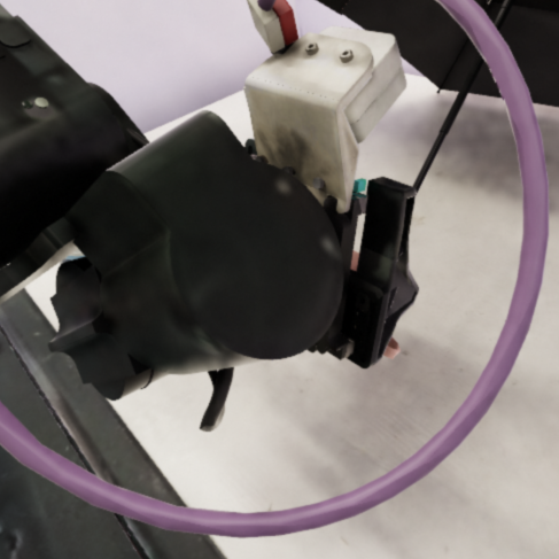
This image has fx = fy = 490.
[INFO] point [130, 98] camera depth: 85.2cm
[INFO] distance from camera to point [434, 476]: 31.5cm
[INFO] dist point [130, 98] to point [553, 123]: 67.1cm
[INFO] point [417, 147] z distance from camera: 64.7cm
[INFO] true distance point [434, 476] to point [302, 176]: 21.4cm
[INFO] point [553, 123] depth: 63.7cm
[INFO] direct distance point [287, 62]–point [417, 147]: 48.0cm
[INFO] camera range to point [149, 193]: 11.7cm
